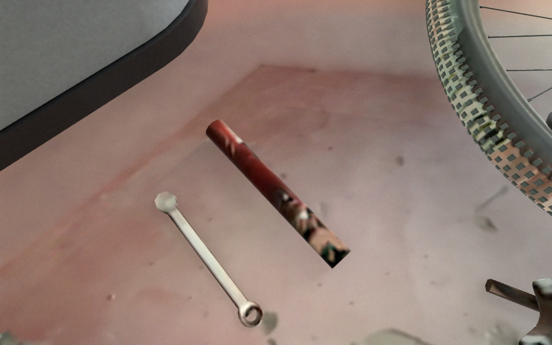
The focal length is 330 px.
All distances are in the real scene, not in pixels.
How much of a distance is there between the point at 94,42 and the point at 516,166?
18.86 inches

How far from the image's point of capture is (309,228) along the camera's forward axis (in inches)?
14.33

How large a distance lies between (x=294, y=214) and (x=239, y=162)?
0.313ft

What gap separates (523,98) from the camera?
0.384m

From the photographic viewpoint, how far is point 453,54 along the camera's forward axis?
399 millimetres

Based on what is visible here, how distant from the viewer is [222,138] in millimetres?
415

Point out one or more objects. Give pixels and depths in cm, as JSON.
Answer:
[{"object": "silver ring spanner", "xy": [168, 199], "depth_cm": 40.7}, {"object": "dark red tube", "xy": [249, 163], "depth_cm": 39.9}, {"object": "large black bike wheel", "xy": [481, 81], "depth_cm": 37.5}, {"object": "dark hexagonal rod", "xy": [499, 289], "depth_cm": 35.1}]

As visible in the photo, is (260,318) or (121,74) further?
(121,74)

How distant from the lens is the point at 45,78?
1.152 feet

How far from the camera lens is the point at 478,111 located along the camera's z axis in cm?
37.2

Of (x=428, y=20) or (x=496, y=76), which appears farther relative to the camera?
(x=428, y=20)

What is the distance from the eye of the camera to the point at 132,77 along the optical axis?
421 mm

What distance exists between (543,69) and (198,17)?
0.465 metres

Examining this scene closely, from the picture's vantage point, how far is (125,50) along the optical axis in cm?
39.3

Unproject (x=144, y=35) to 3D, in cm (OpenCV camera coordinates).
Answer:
(-16.0, -16.6, 39.5)

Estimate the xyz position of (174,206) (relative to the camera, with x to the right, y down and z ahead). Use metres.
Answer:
(-0.125, 0.042, 0.404)

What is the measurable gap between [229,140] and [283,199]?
0.343ft

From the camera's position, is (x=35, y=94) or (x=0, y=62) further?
(x=35, y=94)
